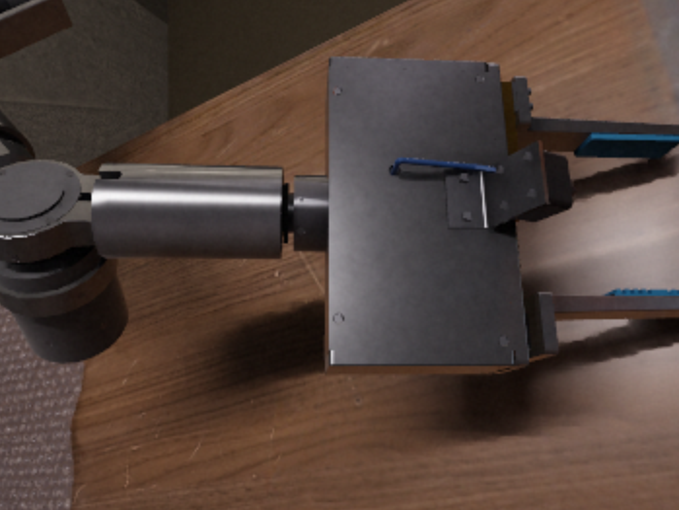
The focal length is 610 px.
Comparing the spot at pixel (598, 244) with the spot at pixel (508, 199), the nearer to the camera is the spot at pixel (508, 199).
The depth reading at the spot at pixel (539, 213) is 25 cm.
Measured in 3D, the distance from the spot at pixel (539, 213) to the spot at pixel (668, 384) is 13 cm.
